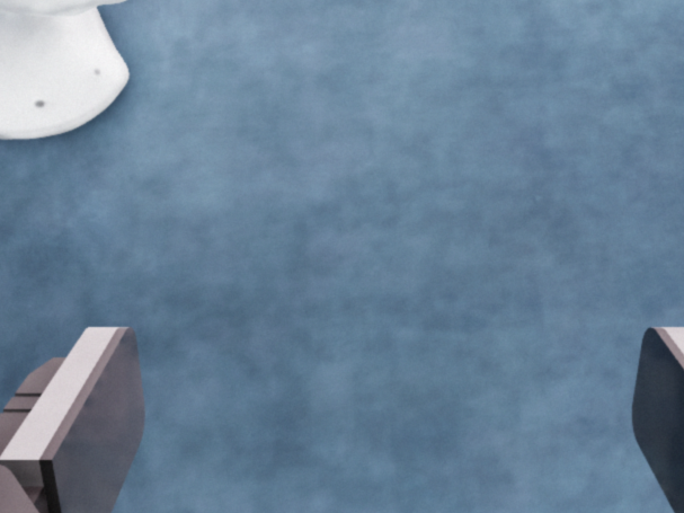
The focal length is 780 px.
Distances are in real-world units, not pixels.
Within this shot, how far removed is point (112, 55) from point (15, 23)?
0.157ft

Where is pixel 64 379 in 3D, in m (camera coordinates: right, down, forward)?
(-0.040, 0.018, 0.114)

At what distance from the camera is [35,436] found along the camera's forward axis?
0.10 m

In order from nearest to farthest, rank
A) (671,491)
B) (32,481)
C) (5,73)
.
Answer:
(32,481) < (671,491) < (5,73)

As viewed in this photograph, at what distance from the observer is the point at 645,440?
0.427ft

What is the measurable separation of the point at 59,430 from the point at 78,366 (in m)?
0.02

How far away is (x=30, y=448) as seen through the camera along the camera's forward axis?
0.10 m

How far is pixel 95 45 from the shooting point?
388 mm

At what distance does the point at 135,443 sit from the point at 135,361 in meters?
0.01

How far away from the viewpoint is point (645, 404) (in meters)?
0.13

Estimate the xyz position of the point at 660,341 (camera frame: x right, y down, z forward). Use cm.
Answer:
(5.0, 1.3, 12.3)

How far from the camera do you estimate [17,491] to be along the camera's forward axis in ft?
0.30

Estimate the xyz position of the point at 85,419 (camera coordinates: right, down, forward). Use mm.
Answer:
(-35, 22, 108)

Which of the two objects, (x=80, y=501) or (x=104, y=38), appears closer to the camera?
(x=80, y=501)

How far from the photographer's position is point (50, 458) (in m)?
0.10

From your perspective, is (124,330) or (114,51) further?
(114,51)

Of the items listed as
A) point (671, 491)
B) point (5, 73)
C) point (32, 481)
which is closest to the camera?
point (32, 481)

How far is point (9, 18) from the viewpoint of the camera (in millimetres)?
355

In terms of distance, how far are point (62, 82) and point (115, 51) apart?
0.03m

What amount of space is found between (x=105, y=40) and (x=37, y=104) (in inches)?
1.83

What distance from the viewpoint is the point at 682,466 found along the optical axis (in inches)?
4.53

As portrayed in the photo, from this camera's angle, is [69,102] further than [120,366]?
Yes

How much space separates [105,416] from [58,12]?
22.1 cm
